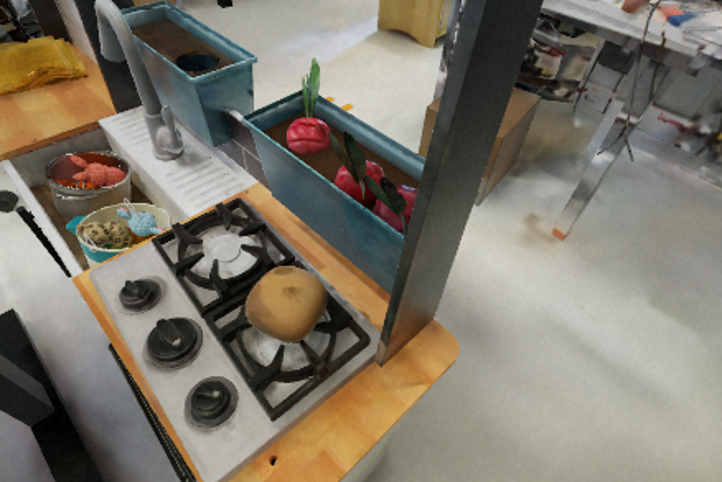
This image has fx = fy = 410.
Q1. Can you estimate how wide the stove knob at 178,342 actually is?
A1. 5.0 centimeters

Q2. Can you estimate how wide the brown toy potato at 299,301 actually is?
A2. 7.2 centimeters

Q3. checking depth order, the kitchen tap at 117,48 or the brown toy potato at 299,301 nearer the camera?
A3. the brown toy potato

